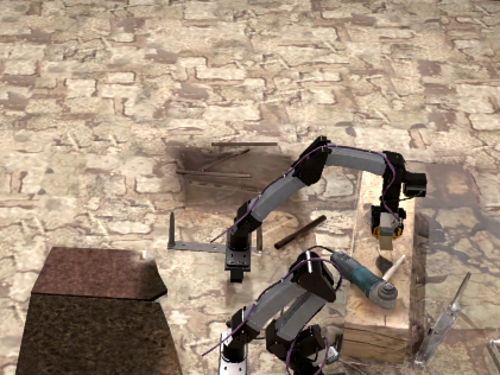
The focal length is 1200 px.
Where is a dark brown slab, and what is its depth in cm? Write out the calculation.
Pixel: (100, 351)
Edges: (21, 341), (175, 349)
Size in the image = √((175 - 21)² + (349 - 341)²) = 154 px
Real size ≈ 46.3 cm
Distance from the camera = focal length × real size / size in the image = 1200 × 46.3 / 154 = 360.8 cm
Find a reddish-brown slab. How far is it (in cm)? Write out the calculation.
Pixel: (69, 275)
Edges: (40, 270), (160, 276)
Size in the image = √((160 - 40)² + (276 - 270)²) = 120 px
Real size ≈ 38.8 cm
Distance from the camera = focal length × real size / size in the image = 1200 × 38.8 / 120 = 388.0 cm
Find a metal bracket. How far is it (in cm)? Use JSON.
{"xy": [194, 246], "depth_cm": 401.0}
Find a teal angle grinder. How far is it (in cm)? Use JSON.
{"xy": [350, 265], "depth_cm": 360.0}
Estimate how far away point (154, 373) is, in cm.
349.2
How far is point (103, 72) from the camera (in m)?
4.990
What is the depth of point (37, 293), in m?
3.804
